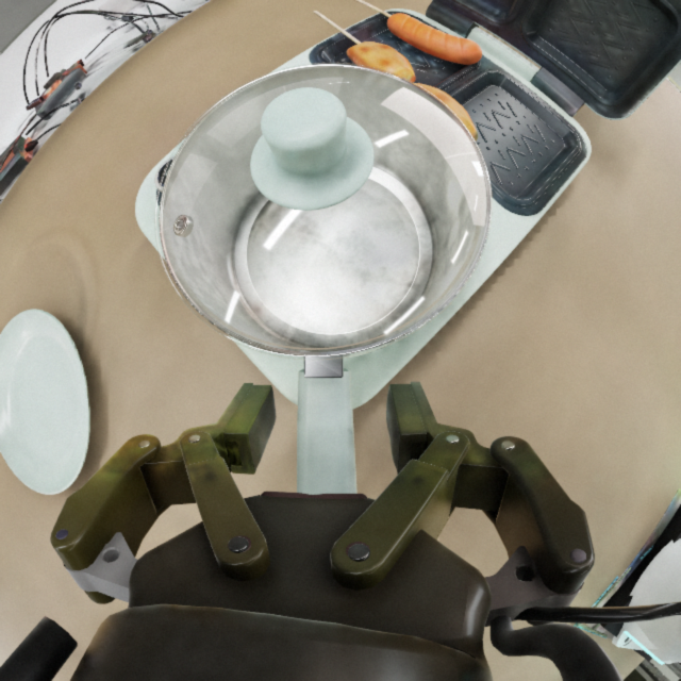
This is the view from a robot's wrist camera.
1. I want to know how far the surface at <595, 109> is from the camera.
approx. 20.8 cm
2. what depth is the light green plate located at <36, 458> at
approx. 27.6 cm
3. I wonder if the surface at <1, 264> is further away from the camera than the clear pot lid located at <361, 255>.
yes
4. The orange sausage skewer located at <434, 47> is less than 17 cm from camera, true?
no
